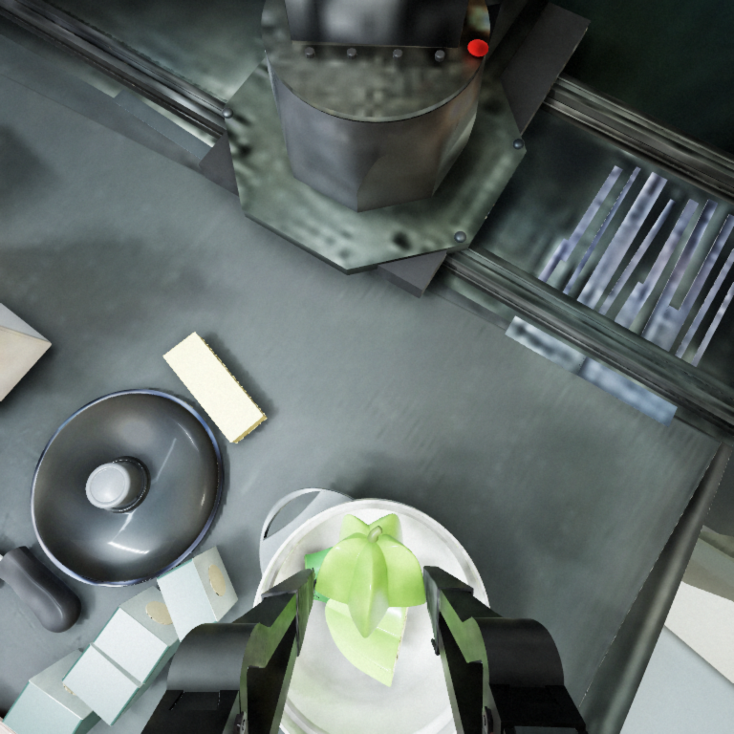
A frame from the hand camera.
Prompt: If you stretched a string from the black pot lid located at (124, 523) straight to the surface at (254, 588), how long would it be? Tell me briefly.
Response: Approximately 8.9 cm.

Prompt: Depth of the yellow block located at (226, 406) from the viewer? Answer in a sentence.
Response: It's roughly 26.5 cm from the lens.

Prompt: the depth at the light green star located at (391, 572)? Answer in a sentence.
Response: The camera is 17.0 cm from the light green star located at (391, 572).

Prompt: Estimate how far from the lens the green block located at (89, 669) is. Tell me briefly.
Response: Depth: 21.0 cm.

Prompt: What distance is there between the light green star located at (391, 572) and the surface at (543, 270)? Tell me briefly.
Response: roughly 24.1 cm

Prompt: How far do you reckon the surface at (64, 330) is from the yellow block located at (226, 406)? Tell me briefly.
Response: Straight line: 13.8 cm.

